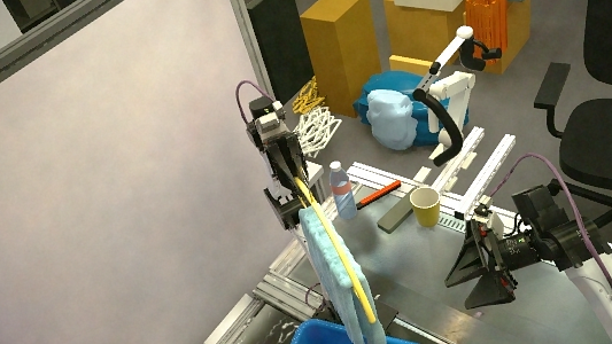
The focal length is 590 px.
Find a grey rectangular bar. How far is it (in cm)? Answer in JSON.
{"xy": [400, 215], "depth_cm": 175.4}
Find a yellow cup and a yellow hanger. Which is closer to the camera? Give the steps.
Yellow cup: at (419, 198), depth ≈ 173.6 cm
Yellow hanger: at (333, 239), depth ≈ 102.1 cm
Compare the depths: 102.1 < 173.6
Answer: yellow hanger
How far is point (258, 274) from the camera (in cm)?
176.7
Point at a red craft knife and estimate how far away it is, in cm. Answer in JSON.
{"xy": [374, 196], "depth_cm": 184.5}
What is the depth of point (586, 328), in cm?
137.8
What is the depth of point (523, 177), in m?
2.778
